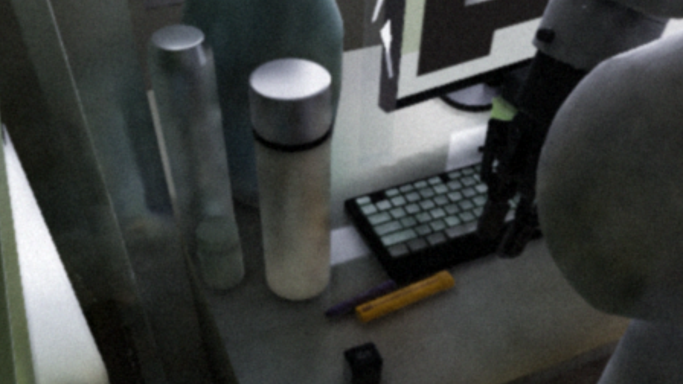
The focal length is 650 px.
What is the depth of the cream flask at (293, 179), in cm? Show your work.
Actual span: about 6.1 cm
Endpoints: (257, 179), (330, 179)
Span in pixels = 330 - 257 = 73 px
Depth = focal length * actual span / span in pixels = 650 * 6.1 / 73 = 54.3 cm
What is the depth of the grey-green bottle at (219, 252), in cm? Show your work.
Actual span: about 7.3 cm
Endpoints: (215, 216), (225, 289)
Span in pixels = sqrt((225 - 215)^2 + (289 - 216)^2) = 74 px
Depth = focal length * actual span / span in pixels = 650 * 7.3 / 74 = 64.1 cm
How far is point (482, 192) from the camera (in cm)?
73.6
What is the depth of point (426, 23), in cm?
71.4
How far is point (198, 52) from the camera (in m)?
0.522
